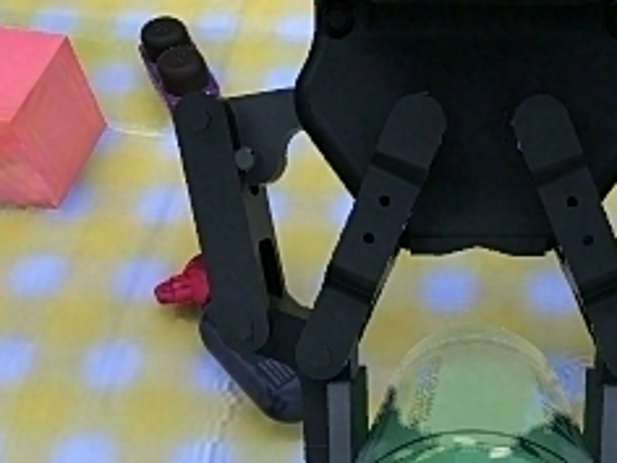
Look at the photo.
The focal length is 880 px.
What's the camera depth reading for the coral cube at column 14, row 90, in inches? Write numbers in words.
Twenty inches.
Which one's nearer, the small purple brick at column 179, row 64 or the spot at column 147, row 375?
The spot at column 147, row 375.
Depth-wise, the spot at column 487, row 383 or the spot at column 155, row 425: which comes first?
The spot at column 487, row 383.
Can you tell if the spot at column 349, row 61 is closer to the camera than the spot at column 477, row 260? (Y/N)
Y.
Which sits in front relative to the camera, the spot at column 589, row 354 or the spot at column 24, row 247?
The spot at column 589, row 354.
